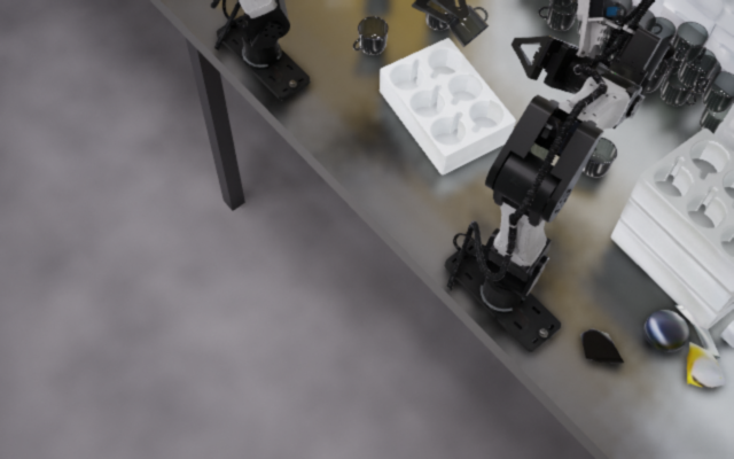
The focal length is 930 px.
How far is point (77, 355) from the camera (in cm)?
219.8
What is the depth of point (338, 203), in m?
2.411
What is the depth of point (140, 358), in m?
2.196
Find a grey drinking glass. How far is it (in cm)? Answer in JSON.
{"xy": [693, 61], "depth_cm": 162.3}
